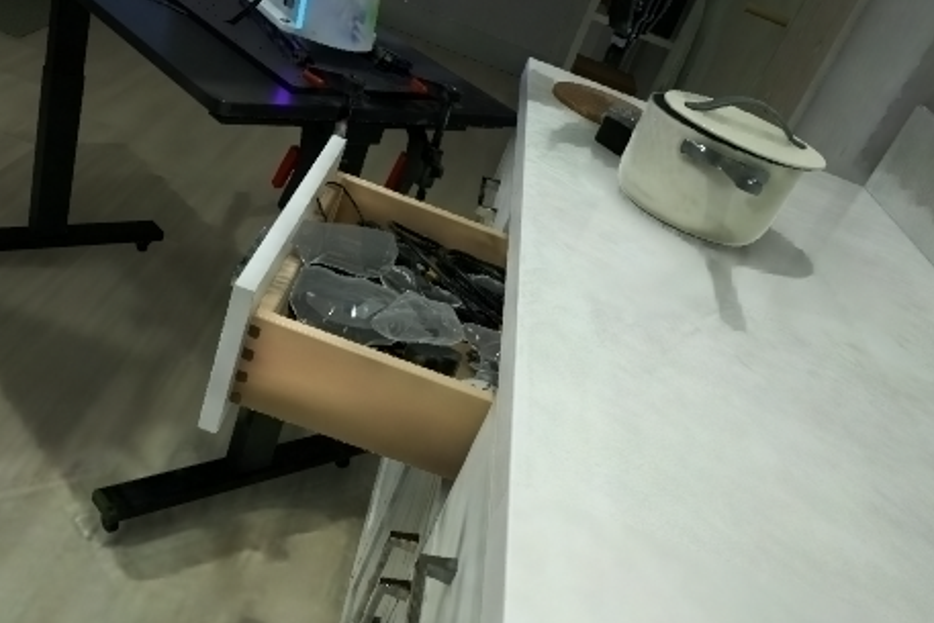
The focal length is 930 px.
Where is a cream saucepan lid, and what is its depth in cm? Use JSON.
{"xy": [751, 131], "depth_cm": 107.6}
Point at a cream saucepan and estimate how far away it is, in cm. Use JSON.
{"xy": [665, 158], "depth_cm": 104.5}
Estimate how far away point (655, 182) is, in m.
1.06
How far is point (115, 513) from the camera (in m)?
1.64
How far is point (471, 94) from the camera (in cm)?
156.2
